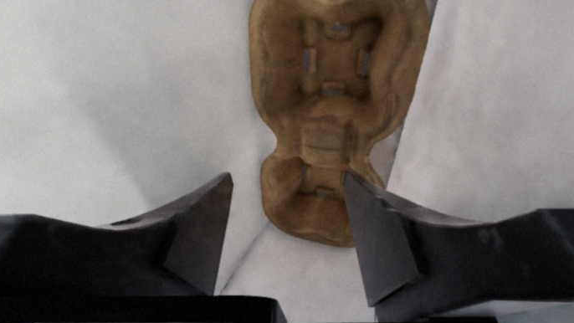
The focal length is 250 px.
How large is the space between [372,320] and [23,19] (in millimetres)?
228

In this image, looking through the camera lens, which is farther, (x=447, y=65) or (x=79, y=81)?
(x=447, y=65)

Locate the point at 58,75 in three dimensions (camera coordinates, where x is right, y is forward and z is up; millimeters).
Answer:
(-71, 77, 26)

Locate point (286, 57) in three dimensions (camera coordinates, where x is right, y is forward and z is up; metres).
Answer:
(-0.001, 0.174, 0.073)

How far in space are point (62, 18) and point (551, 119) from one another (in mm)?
137

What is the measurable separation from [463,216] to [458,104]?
0.053m

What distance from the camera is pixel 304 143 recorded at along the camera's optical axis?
7.40 inches

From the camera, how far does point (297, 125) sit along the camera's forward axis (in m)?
0.194

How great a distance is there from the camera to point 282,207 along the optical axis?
0.247m

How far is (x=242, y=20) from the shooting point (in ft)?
0.496

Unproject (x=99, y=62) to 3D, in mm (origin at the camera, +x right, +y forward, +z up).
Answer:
(-65, 86, 34)

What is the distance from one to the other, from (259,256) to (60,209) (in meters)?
0.162

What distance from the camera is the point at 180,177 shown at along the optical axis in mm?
135

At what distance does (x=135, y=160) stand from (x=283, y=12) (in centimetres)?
12.7

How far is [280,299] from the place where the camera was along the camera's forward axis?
0.188 meters

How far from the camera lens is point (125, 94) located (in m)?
0.097

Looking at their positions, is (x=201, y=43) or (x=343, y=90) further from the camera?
(x=343, y=90)

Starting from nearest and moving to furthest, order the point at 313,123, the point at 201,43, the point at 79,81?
the point at 79,81 < the point at 201,43 < the point at 313,123

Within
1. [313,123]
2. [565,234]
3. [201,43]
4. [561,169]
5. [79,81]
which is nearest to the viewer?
[565,234]

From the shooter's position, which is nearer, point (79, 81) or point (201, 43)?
point (79, 81)

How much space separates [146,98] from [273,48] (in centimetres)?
9.0

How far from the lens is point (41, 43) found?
71 millimetres

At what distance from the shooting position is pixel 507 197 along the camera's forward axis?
0.262ft
